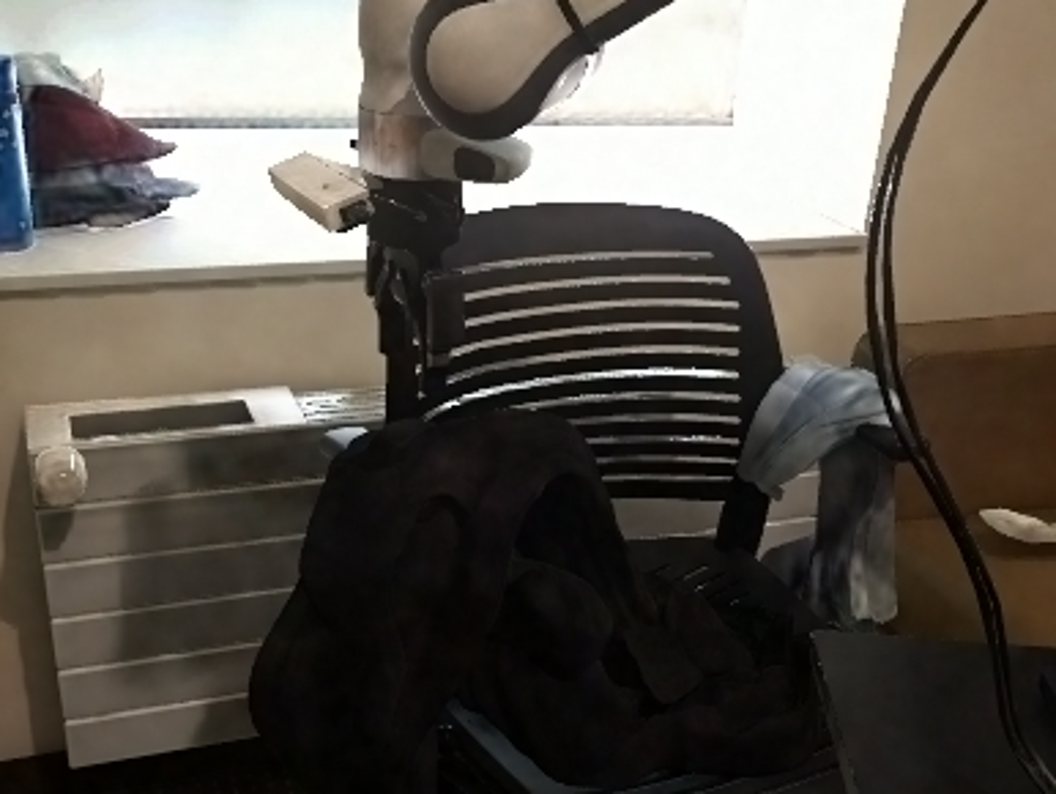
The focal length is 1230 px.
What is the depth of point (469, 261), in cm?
126.4
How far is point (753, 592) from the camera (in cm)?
142.0
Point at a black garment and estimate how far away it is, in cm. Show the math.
Location: (529, 488)
Edges: (446, 421), (567, 785)
Span in pixels = √((567 - 446)² + (785 - 421)²) = 384 px
Real span ≈ 34.3 cm
Distance from the camera = focal length × real span / span in pixels = 1230 × 34.3 / 384 = 109.9 cm
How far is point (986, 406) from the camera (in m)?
1.636
